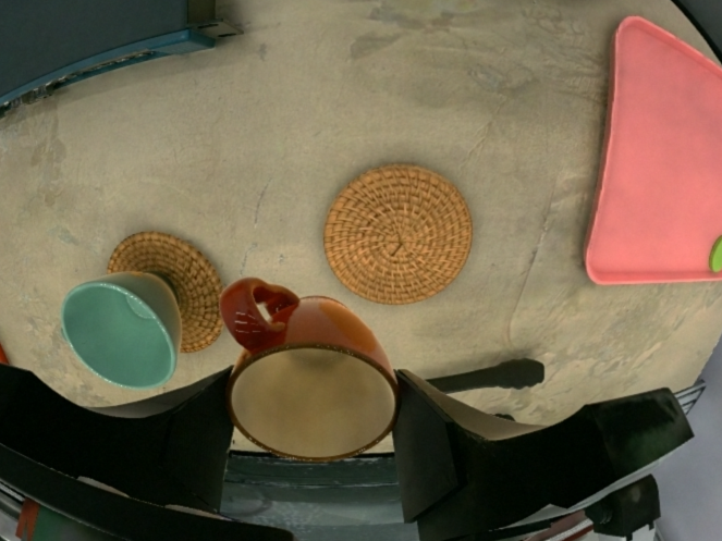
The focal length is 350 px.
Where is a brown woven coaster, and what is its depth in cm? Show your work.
Pixel: (384, 245)
Edge pixels: (322, 234), (473, 234)
Size in pixels = 473 - 322 = 151 px
Physical size ≈ 10.1 cm
Distance = focal length · physical size / size in pixels = 350 · 10.1 / 151 = 23.4 cm
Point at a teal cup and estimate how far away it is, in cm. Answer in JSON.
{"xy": [125, 334], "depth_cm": 22.8}
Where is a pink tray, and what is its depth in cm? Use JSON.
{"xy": [675, 199], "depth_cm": 21.4}
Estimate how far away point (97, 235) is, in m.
0.22
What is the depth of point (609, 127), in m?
0.18
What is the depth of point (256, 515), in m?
0.42
